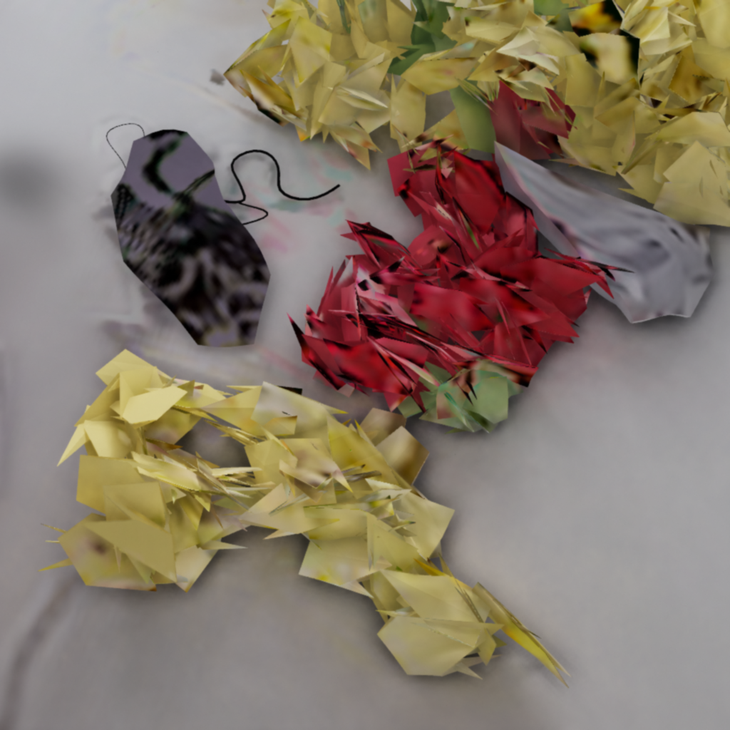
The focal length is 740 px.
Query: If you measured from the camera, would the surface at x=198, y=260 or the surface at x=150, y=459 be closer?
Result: the surface at x=150, y=459
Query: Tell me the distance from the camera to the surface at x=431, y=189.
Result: 45.4cm
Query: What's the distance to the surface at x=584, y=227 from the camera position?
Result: 42.3cm
